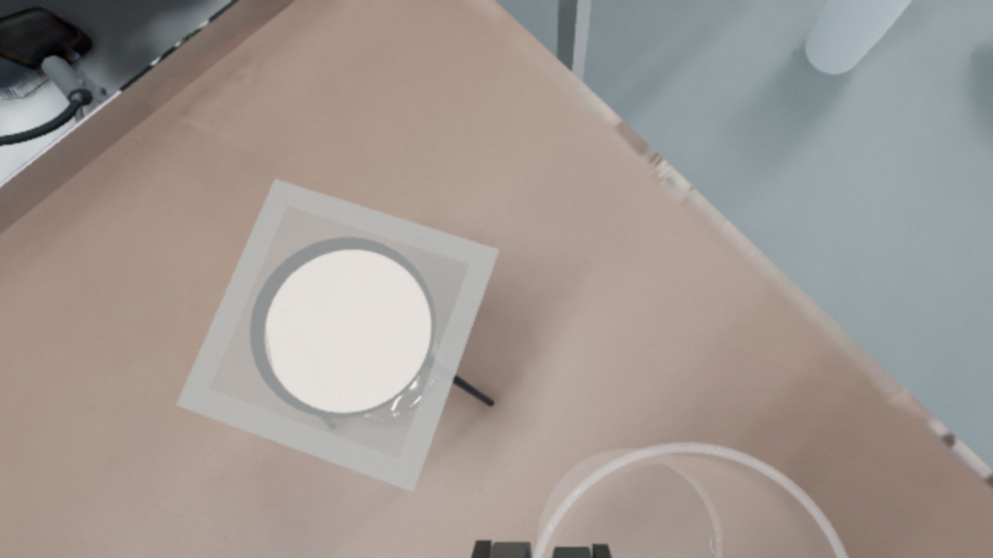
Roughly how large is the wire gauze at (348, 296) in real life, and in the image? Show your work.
Physical span ≈ 12.7 cm
Opposite edges: (294, 448), (380, 211)
Span in the image = √((380 - 294)² + (448 - 211)²) = 252 px
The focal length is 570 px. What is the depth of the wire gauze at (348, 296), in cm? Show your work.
Distance = focal length × physical span / span in the image = 570 × 12.7 / 252 = 28.7 cm
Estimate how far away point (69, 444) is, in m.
0.403
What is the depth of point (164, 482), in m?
0.398
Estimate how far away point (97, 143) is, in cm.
43.4
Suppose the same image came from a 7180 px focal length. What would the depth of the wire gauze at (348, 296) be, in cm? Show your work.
Distance = focal length × physical span / span in the image = 7180 × 12.7 / 252 = 361.8 cm
